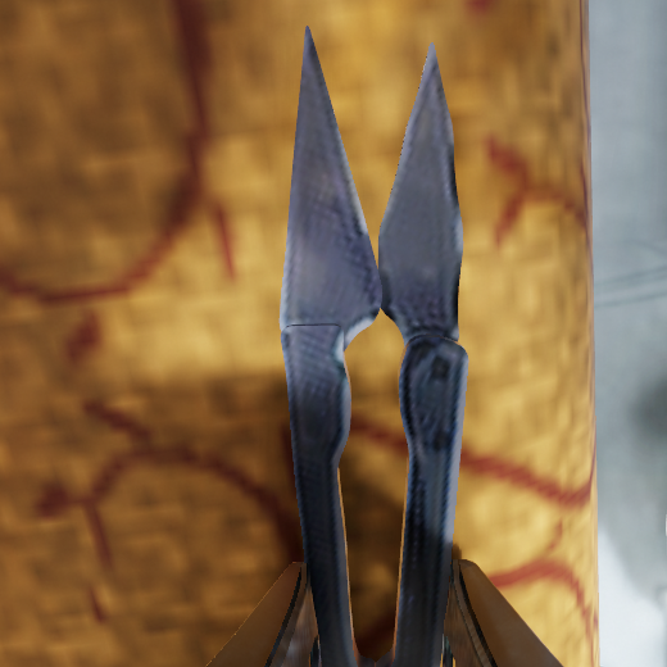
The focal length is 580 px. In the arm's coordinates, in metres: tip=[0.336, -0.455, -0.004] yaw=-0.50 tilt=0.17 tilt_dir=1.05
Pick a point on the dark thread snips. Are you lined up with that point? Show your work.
Dark thread snips: at (334, 277)
Spot straight below the gripper: (377, 580)
Error right in the image: about -0.005 m
Error up in the image: about 0.055 m
Image right, in the arm's axes = (cos(yaw), sin(yaw)) = (cos(-0.50), sin(-0.50)) = (0.878, -0.479)
Image up, in the arm's axes = (-sin(yaw), cos(yaw)) = (0.479, 0.878)
Move = error right * image right + error up * image up = -0.005 * (0.878, -0.479) + 0.055 * (0.479, 0.878) = (0.022, 0.051) m
Goal = tip + move = (0.336, -0.455) + (0.022, 0.051) = (0.358, -0.404) m
Length of the move = sqrt(0.022^2 + 0.051^2) = 0.056 m
Lined up (within 0.02 m)? 0.056 >= 0.02, so no
